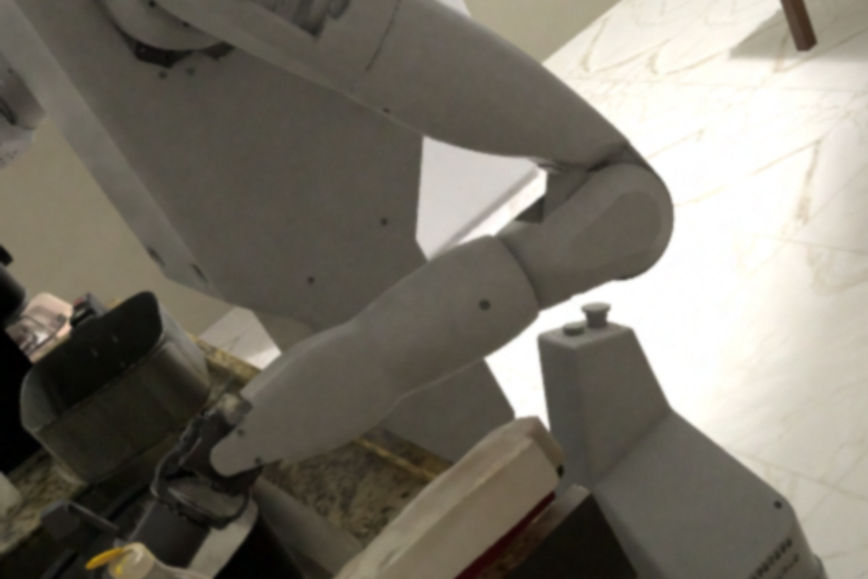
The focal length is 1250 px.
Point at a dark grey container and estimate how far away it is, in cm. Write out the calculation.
Pixel: (119, 363)
Edges: (37, 438), (178, 323)
Span in pixels = √((178 - 37)² + (438 - 323)²) = 182 px
Actual span ≈ 21.0 cm
Distance = focal length × actual span / span in pixels = 1250 × 21.0 / 182 = 144.2 cm
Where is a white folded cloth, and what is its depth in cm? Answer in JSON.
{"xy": [426, 525], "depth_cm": 85.4}
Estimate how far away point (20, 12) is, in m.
1.094
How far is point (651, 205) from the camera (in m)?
1.176
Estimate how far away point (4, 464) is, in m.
1.538
